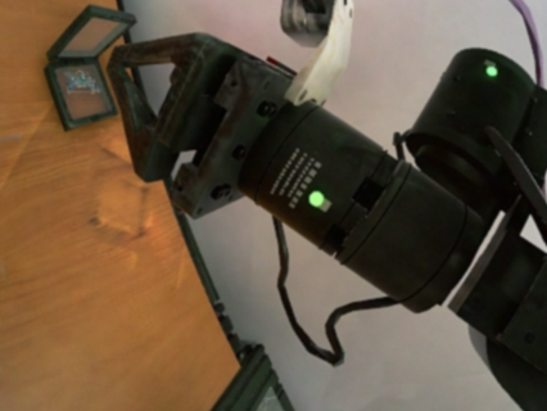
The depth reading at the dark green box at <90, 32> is 22 cm.
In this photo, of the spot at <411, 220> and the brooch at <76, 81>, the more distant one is the brooch at <76, 81>.
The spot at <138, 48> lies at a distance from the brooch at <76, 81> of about 17 cm.
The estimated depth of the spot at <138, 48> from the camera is 13 cm.
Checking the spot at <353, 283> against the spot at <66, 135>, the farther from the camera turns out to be the spot at <353, 283>.
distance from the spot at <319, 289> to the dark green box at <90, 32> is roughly 37 cm
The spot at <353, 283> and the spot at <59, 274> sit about 31 cm from each other.
